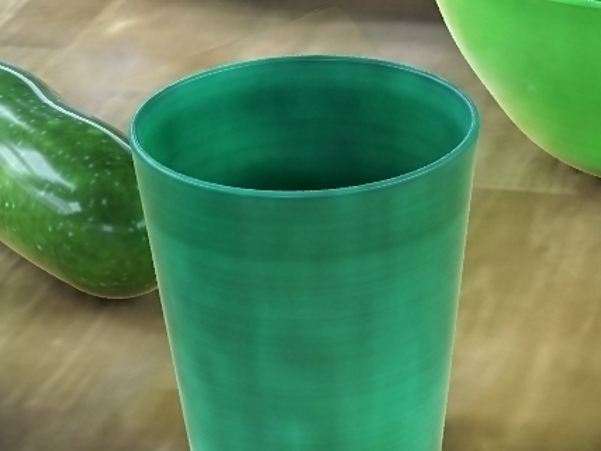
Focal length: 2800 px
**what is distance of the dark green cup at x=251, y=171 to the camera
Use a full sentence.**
The dark green cup at x=251, y=171 is at a depth of 63.6 cm.

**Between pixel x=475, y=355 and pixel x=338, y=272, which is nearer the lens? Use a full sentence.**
Pixel x=338, y=272 and pixel x=475, y=355 differ in depth, and the closer of them is pixel x=338, y=272.

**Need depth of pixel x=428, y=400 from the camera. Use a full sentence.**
Relative to the camera, pixel x=428, y=400 sits at a depth of 60.7 cm.

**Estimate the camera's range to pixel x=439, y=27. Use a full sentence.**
Along the camera's viewing axis, pixel x=439, y=27 is 87.1 cm out.

